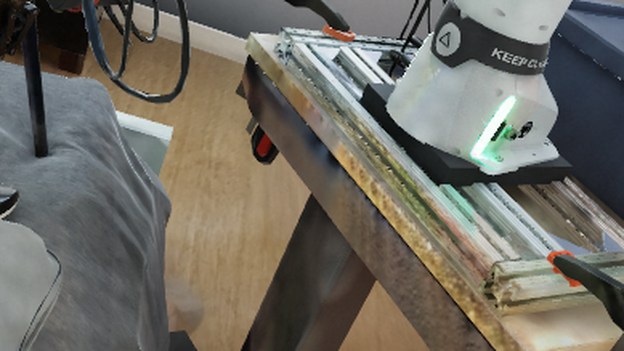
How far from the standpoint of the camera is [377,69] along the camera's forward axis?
3.555 ft

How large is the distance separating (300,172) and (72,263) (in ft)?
1.002

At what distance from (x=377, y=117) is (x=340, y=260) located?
0.174 meters

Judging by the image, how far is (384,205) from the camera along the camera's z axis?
0.904 m

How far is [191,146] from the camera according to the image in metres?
2.280

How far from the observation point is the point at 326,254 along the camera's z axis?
992 millimetres

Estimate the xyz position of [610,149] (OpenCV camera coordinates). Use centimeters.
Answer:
(37.7, -3.2, 106.4)

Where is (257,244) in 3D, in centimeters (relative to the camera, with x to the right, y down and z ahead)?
(-13.8, 17.3, 202.5)

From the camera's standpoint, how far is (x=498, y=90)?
34.11 inches

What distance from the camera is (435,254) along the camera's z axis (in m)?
0.840

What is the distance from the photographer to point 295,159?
3.419 ft

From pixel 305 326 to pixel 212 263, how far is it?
89.5 centimetres

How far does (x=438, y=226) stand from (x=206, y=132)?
5.242 feet

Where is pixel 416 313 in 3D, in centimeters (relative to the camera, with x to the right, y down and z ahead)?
(10.9, 14.6, 86.2)

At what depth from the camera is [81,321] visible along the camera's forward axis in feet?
3.017

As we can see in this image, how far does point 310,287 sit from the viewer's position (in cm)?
102.0
